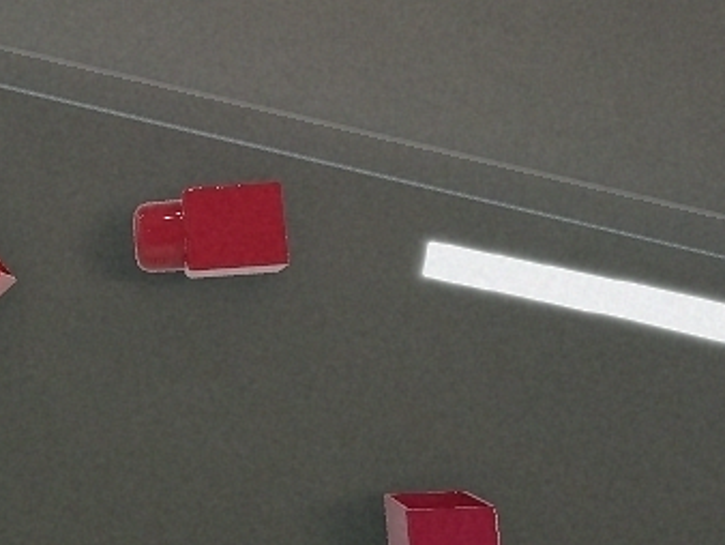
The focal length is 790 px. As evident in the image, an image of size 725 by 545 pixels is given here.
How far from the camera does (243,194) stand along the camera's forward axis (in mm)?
296

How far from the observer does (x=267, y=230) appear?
29.7cm

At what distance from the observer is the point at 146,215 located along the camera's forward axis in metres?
0.291

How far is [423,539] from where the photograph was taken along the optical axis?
30.0 centimetres
